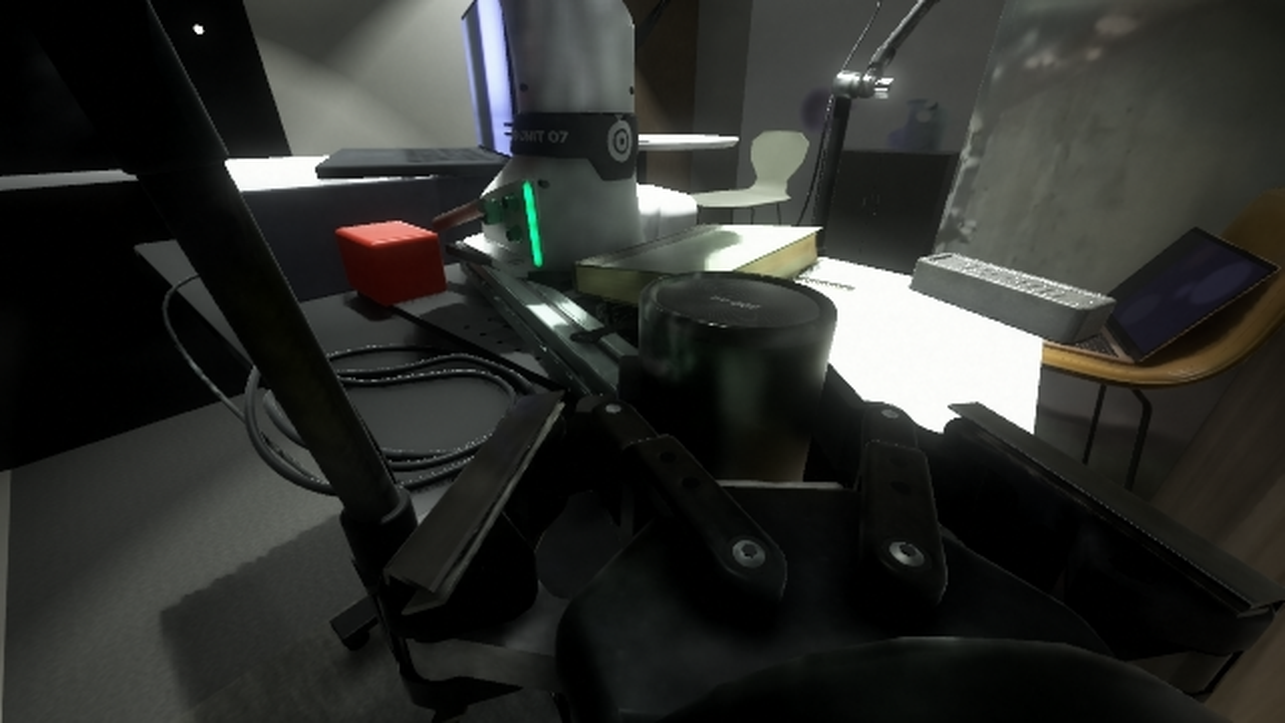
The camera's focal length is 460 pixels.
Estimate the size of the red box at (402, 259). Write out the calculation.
Actual span ≈ 11.0 cm
Edges: (345, 270), (441, 252)
Span in pixels = √((441 - 345)² + (270 - 252)²) = 98 px
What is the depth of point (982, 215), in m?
1.196
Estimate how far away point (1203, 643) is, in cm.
7.2
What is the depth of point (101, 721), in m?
0.961
